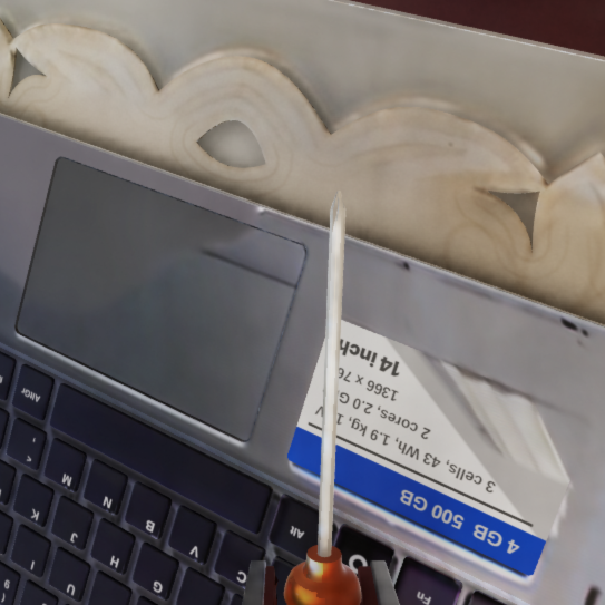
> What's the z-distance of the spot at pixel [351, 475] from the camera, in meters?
It's roughly 0.262 m from the lens.
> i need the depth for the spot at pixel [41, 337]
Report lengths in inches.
12.3 in or so.
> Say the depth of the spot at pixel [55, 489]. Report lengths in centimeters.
About 31.4 cm from the camera.
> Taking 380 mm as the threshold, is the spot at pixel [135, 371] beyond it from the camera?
no
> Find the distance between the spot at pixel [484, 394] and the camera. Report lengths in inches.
9.6 in or so.
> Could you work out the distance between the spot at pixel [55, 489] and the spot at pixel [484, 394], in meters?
Close to 0.168 m.
